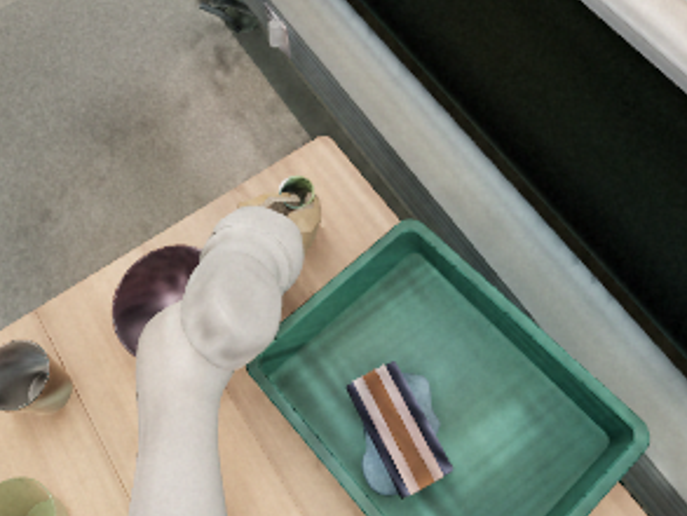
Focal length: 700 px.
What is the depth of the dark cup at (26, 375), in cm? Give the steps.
Real size ≈ 7.9 cm
Opposite edges: (23, 412), (29, 340)
Apparent size = sqrt((29 - 23)^2 + (412 - 340)^2) = 72 px
Distance from the camera = focal length * real size / apparent size = 700 * 7.9 / 72 = 76.8 cm
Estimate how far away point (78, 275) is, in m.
1.389
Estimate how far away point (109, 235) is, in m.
1.424
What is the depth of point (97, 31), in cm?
167.0
